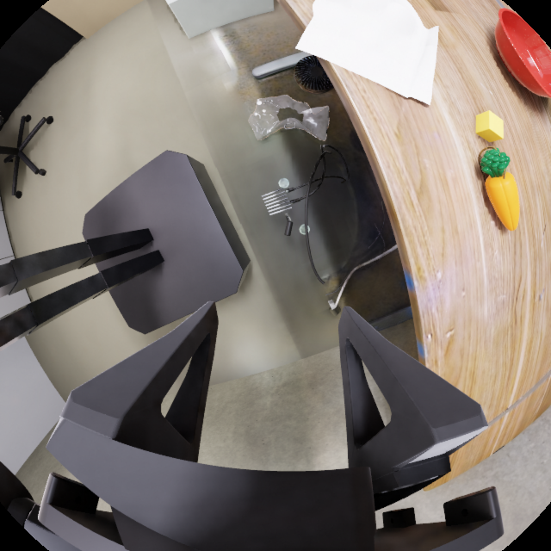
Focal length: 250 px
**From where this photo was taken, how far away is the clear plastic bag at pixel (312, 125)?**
about 918 mm

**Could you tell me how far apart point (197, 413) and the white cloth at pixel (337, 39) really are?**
about 329 mm

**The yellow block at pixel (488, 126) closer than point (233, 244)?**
yep

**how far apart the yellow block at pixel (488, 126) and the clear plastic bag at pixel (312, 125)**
about 899 mm

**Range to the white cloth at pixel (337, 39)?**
about 167 mm

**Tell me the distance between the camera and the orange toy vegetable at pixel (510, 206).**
about 176 mm

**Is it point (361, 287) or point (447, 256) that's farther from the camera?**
point (361, 287)

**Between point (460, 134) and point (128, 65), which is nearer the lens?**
point (460, 134)

